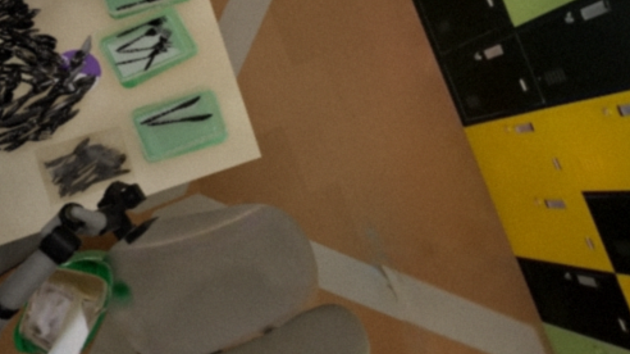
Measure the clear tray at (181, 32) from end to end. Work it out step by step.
Real size ≈ 23.3 cm
Edge pixels: (103, 59), (185, 23)
Apparent size = sqrt((185 - 103)^2 + (59 - 23)^2) = 90 px
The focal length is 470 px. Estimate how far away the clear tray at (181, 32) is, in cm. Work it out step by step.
Depth = focal length * real size / apparent size = 470 * 23.3 / 90 = 121.7 cm
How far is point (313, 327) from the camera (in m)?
1.501
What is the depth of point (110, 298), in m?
1.385
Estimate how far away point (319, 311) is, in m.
1.561
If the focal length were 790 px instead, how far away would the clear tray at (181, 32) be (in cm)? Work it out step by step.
Depth = focal length * real size / apparent size = 790 * 23.3 / 90 = 204.5 cm
